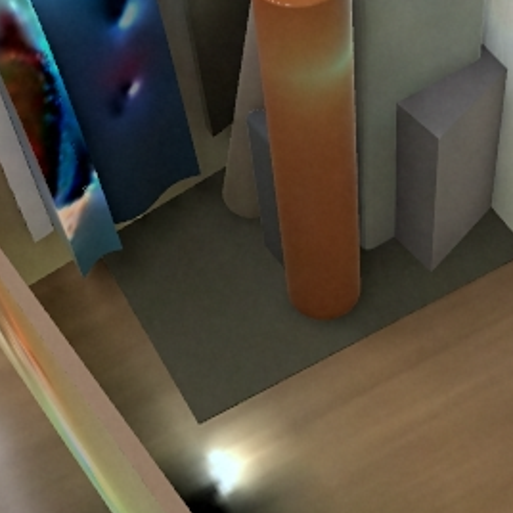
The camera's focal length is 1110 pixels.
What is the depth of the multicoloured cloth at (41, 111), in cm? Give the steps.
Physical size ≈ 7.1 cm
Opposite edges: (13, 123), (68, 101)
Apparent size = √((68 − 13)² + (123 − 101)²) = 59 px
Depth = focal length × physical size / apparent size = 1110 × 7.1 / 59 = 133.6 cm
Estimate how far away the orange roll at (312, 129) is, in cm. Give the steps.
Physical size ≈ 10.2 cm
Opposite edges: (268, 133), (355, 126)
Apparent size = √((355 − 268)² + (133 − 126)²) = 87 px
Depth = focal length × physical size / apparent size = 1110 × 10.2 / 87 = 130.1 cm
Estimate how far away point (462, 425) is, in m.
1.457
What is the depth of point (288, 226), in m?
1.424
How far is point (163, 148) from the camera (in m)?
1.543
